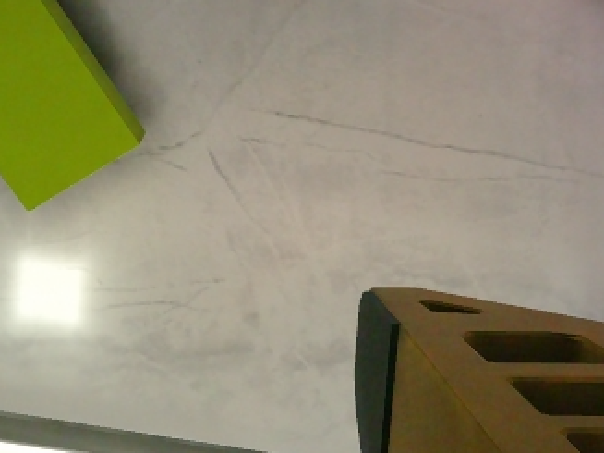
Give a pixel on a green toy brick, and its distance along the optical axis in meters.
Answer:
(78, 126), 0.196 meters

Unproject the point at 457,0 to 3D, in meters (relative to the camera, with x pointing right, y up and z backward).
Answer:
(0.035, 0.050, -0.202)

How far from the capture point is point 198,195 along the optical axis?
218 millimetres

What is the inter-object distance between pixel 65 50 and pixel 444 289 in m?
0.11

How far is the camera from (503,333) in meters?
0.08

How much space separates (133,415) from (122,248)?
4.9 centimetres

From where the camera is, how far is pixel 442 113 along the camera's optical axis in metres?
0.21

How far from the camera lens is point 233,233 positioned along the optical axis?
222 millimetres

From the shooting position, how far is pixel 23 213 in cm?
21.9

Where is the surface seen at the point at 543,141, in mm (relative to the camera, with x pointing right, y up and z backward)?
(57, 20, -214)

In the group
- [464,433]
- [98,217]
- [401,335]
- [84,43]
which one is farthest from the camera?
[98,217]

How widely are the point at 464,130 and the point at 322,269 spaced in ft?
0.16

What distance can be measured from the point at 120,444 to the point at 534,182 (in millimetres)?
134

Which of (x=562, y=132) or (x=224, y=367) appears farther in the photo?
(x=224, y=367)

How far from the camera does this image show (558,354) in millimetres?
79

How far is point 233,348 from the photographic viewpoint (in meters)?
0.23

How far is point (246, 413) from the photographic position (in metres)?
0.24

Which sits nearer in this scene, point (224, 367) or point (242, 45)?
point (242, 45)
